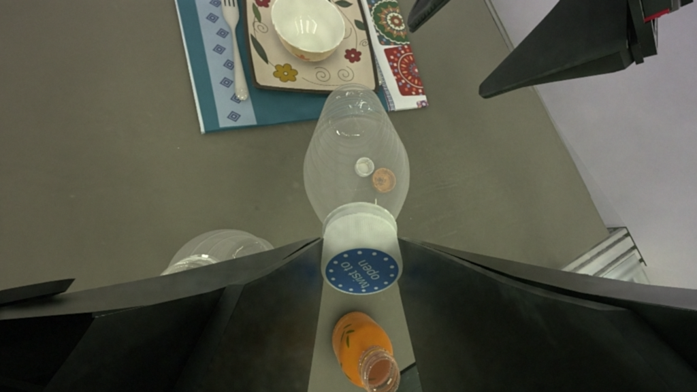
Input: How much more distant from the viewpoint is the white bowl located at (301, 28) than the clear bottle located at (368, 159)? Measure in centimetres. No need to be exact. Answer in JSON.
Output: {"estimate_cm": 27}
Input: What's the 3D distance the orange bottle located at (372, 359) to pixel (101, 137)? Measure in centimetres. No need to be exact. Answer in JSON.
Output: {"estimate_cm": 43}
Input: In this photo, does pixel (299, 49) lie less than 16 centimeters from the point the shot was taken from? Answer in JSON.
Output: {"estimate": false}
Input: How much farther from the viewer is the orange bottle located at (372, 359) than the bottle cap located at (346, 250)? Measure in centimetres. No need to be exact. Answer in JSON.
Output: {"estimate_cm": 15}
Input: Quick one: depth of pixel (194, 54)? Measure in centimetres. No need to be exact. Answer in JSON.
Output: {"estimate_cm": 34}
Input: Range to pixel (102, 158)? Measure in centimetres. No need to be exact. Answer in JSON.
Output: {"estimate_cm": 29}
